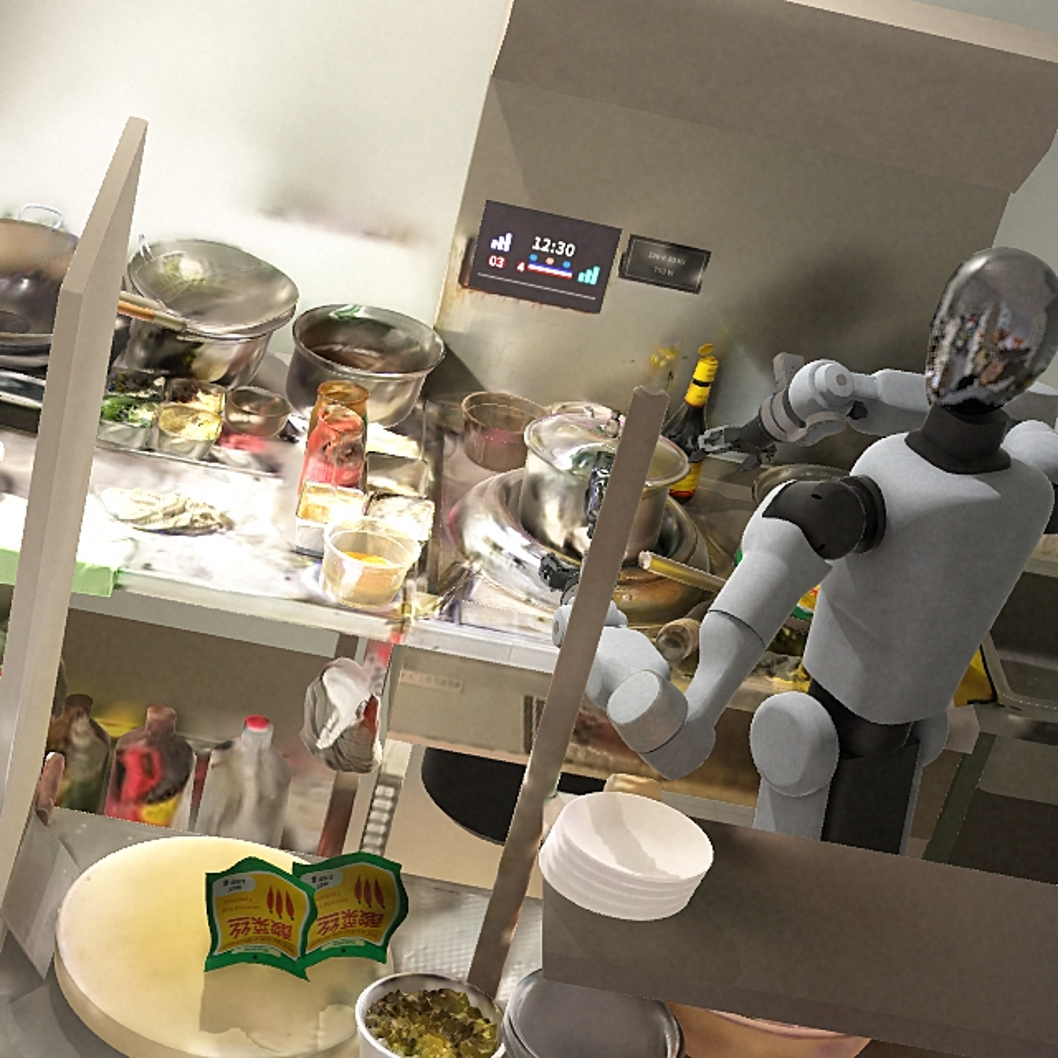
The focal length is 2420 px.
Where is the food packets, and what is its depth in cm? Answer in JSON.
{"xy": [266, 896], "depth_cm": 268.0}
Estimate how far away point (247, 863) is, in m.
2.649
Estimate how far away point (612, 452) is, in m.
3.846
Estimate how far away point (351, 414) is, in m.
3.835
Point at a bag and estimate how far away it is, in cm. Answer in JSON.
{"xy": [352, 710], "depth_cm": 367.7}
